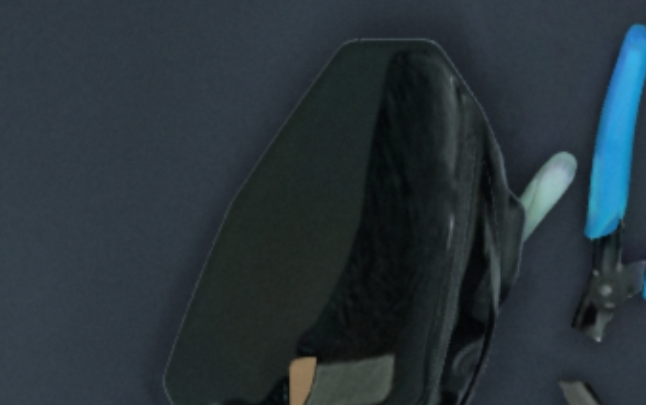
the blue handled cutting pliers at column 610, row 156 z-depth	625 mm
the surface at column 242, row 227 distance to camera	621 mm
viewer distance to the black pouch at column 347, row 342	585 mm
